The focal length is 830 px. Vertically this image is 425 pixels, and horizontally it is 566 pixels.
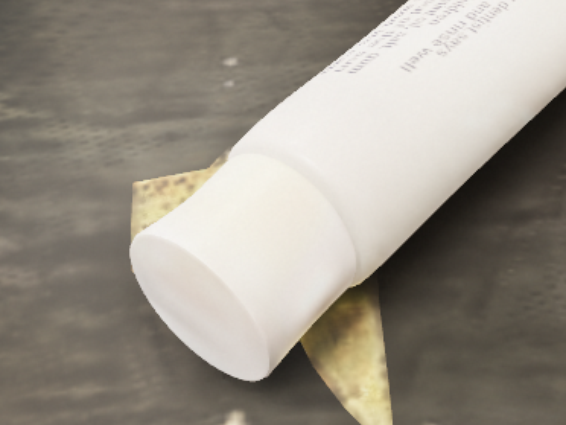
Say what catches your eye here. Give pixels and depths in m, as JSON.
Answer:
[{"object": "white tube", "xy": [368, 121], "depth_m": 0.139}]

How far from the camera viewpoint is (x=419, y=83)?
0.147 metres

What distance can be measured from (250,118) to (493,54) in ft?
0.190

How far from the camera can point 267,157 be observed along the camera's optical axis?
136mm

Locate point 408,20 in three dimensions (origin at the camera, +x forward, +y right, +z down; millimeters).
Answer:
(163, 25, -38)

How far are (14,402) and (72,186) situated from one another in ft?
0.165

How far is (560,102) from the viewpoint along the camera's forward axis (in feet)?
0.609

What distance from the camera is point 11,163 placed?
18.4cm

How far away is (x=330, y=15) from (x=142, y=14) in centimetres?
4.8

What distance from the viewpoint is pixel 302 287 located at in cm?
12.8

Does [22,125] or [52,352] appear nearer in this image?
[52,352]

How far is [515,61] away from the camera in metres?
0.157

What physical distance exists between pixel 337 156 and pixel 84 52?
0.317ft

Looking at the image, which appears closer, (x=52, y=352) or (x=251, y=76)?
(x=52, y=352)

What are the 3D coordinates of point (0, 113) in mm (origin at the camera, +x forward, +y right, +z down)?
(194, -66, -23)

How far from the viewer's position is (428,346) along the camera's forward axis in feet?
0.492

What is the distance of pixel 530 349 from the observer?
148 mm
